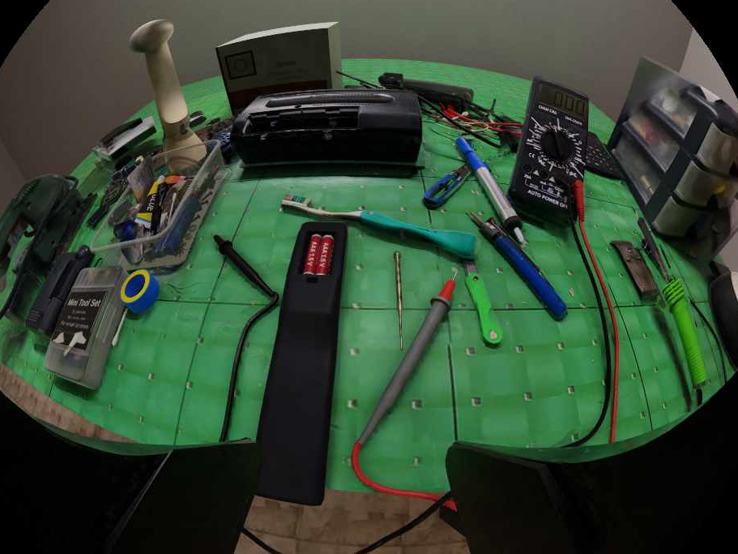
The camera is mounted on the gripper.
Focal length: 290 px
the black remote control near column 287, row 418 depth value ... 160 millimetres.
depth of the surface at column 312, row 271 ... 223 millimetres.
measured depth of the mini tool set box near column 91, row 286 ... 202 millimetres.
